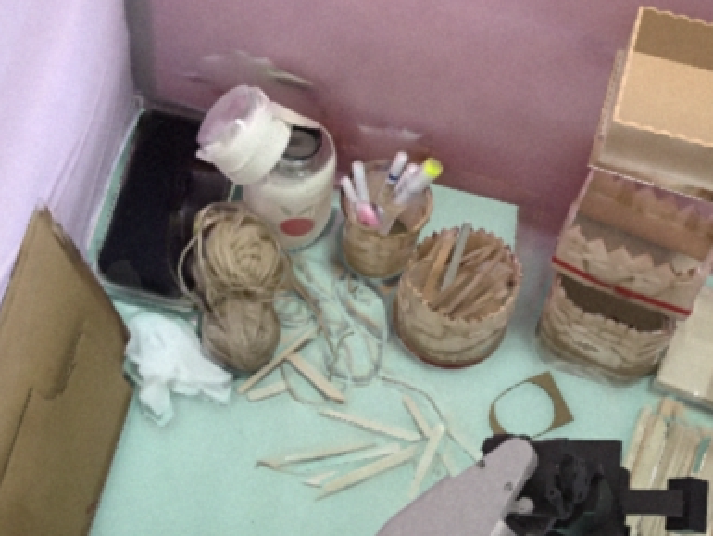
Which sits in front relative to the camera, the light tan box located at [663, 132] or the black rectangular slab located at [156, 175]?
light tan box
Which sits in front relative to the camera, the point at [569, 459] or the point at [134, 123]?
point at [569, 459]
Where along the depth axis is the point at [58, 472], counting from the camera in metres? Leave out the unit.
1.82
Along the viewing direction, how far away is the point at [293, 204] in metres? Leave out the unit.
1.91
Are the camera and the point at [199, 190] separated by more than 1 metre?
yes
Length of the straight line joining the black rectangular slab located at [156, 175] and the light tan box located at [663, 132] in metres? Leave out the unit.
0.55
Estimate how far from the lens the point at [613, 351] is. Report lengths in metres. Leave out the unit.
1.92
